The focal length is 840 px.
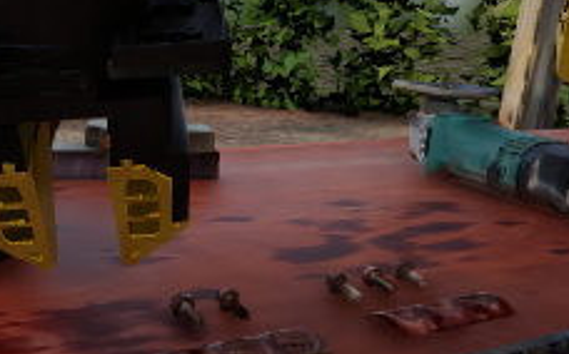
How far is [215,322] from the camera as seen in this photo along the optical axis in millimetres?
402

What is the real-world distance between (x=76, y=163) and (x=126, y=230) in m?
0.455

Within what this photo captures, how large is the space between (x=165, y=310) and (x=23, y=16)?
21.5cm

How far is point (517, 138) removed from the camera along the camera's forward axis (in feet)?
2.454

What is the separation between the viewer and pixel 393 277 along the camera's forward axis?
498 millimetres

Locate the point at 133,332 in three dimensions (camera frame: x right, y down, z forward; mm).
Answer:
(-70, 72, 380)

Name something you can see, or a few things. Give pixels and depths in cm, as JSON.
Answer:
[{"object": "green angle grinder", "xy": [517, 153], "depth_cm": 72.8}]

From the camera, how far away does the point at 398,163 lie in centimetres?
92.5

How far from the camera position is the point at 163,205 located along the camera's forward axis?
278 mm

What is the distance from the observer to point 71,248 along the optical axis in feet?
1.686

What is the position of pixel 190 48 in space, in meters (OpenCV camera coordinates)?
(-0.027, -0.036, 0.239)

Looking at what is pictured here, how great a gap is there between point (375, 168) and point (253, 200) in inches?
9.04

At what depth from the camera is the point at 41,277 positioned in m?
0.450

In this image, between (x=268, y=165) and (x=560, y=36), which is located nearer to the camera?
(x=560, y=36)

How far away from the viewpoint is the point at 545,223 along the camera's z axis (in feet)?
2.205

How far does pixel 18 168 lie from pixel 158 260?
0.253m
